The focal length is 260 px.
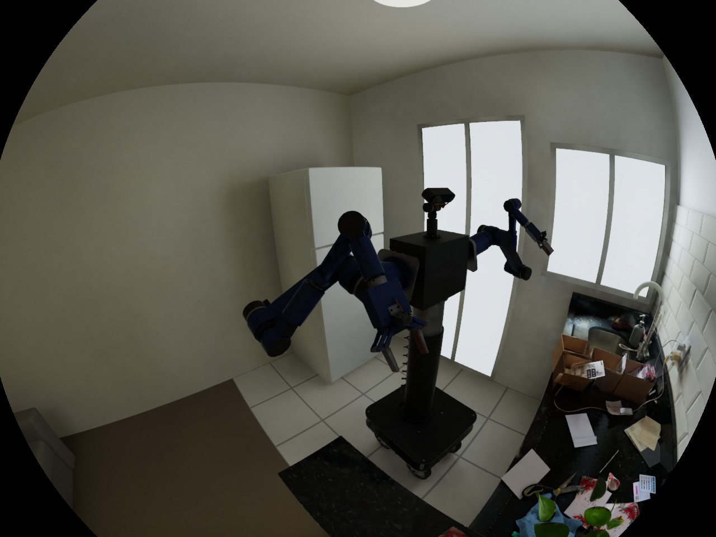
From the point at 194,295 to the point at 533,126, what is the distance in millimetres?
2728

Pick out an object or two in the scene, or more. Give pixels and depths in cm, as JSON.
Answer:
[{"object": "white folded paper sheet", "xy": [584, 433], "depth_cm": 49.8}, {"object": "potted plant", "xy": [540, 496], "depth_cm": 23.9}, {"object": "cardboard box", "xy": [566, 386], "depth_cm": 66.8}]

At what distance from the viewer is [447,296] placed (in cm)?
99.5

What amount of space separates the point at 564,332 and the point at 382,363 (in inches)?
64.19

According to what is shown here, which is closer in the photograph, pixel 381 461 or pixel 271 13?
pixel 271 13

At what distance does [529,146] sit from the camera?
1279 millimetres

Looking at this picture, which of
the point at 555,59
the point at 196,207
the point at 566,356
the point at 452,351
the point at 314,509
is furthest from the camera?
the point at 452,351

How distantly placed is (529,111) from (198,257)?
2575 mm

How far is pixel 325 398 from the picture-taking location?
1913mm

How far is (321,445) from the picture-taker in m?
1.469

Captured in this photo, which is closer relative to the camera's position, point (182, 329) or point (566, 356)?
point (566, 356)

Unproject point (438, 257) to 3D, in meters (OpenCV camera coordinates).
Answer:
(0.288, -0.039, 0.894)

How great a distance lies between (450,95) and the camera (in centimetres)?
155.8

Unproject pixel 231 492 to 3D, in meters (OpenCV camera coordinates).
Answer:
(-0.788, 1.394, 1.032)

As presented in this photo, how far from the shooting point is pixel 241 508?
936 mm

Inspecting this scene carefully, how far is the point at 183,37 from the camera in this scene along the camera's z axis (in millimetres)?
738

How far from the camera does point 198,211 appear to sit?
1.656 meters

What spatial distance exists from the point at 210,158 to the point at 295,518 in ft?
8.099
